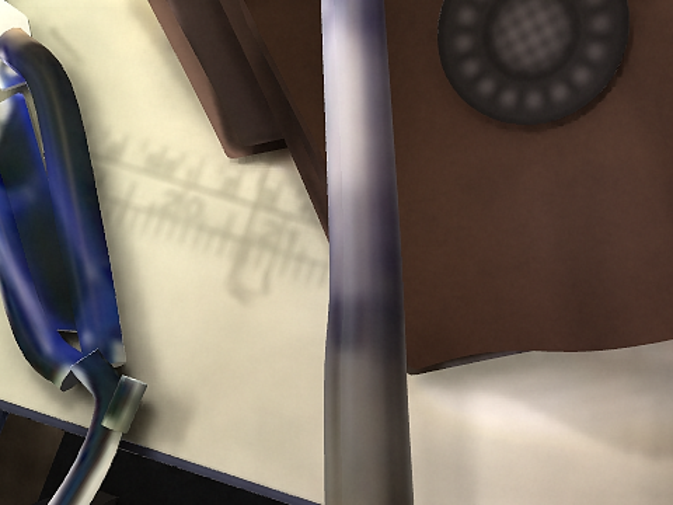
**Straight-line distance, the blue thread snips at x=51, y=209 to the spot at pixel x=525, y=122?**
Estimated: 0.109 m.

**How far does the camera sit from the blue thread snips at x=51, y=209?**
Depth: 0.175 m.

**whats closer to the camera the spot at pixel x=227, y=65 or the spot at pixel x=401, y=89**
It looks like the spot at pixel x=401, y=89 is nearer.

**If I'm looking through this camera, how far away is the spot at pixel x=553, y=157?**
Maybe 0.142 m.

**How far is the spot at pixel x=583, y=77 to the spot at pixel x=553, y=157?**
Around 0.016 m.

**depth from camera for the spot at pixel x=583, y=77**
The depth is 0.134 m.

**Tell me the distance from the camera to the spot at pixel x=569, y=285.**
Depth: 0.144 m.

